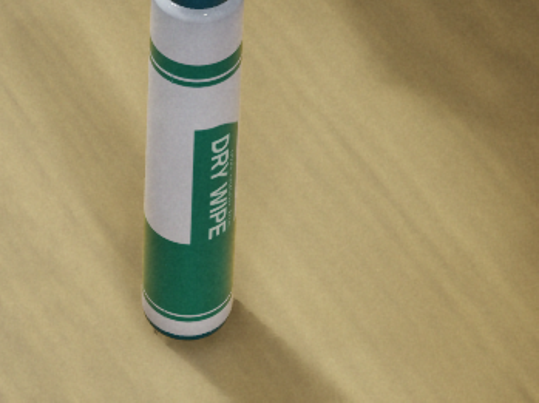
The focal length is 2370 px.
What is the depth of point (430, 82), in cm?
53.3
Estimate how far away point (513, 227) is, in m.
0.507
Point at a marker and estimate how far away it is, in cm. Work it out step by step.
Location: (176, 266)
Endpoints: (145, 155), (239, 158)
Size in pixels = sqrt((239 - 145)^2 + (158 - 155)^2) = 94 px
True size ≈ 1.8 cm
Distance = focal length * true size / size in pixels = 2370 * 1.8 / 94 = 45.4 cm
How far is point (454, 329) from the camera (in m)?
0.489
